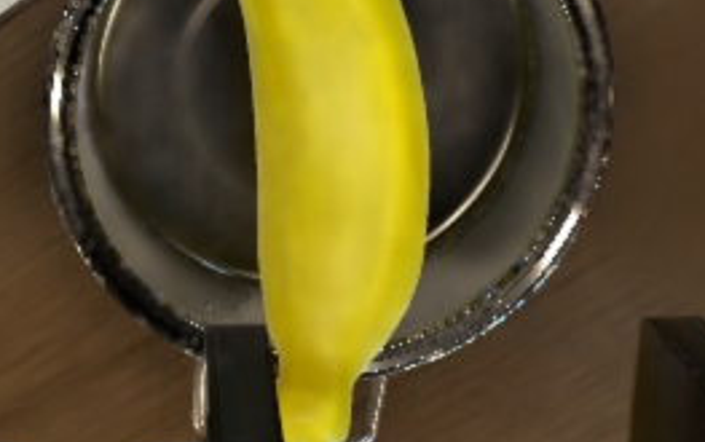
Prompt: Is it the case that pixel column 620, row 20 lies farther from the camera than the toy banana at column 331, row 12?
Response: yes

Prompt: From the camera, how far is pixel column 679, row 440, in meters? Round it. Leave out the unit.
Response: 0.16

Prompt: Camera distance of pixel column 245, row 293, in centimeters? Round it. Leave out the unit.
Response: 28

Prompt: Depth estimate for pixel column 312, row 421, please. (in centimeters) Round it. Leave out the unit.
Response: 23

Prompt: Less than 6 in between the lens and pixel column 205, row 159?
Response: no

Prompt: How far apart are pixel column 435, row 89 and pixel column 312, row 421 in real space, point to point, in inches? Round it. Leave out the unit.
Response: 3

